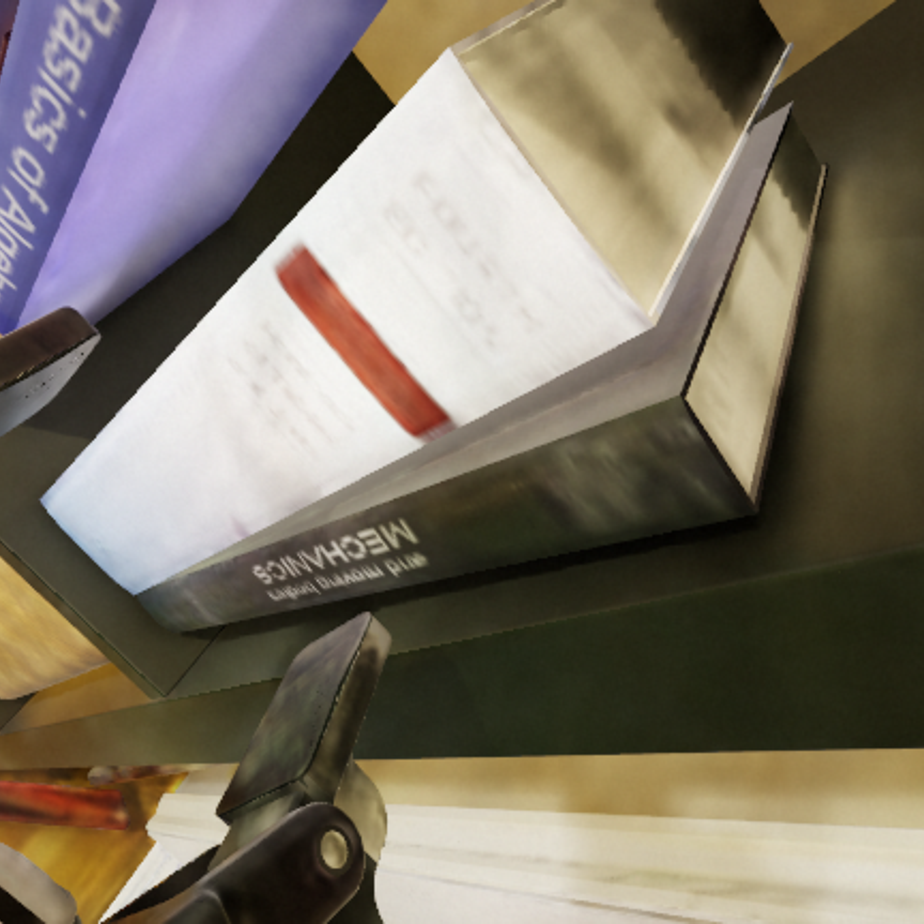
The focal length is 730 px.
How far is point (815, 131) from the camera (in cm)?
26.6
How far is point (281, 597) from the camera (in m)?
0.22
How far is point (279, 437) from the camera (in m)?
0.18
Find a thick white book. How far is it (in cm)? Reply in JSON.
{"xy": [578, 206], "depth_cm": 11.5}
